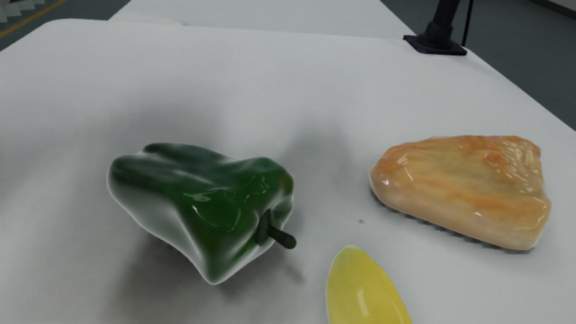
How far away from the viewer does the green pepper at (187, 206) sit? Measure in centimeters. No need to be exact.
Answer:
~13 cm.
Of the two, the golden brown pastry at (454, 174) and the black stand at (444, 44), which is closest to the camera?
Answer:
The golden brown pastry.
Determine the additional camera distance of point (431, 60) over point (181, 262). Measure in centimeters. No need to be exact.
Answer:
~28 cm.
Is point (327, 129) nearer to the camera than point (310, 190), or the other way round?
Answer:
Point (310, 190).
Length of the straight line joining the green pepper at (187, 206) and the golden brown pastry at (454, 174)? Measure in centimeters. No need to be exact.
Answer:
~17 cm.
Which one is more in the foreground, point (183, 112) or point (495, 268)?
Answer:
Point (495, 268).
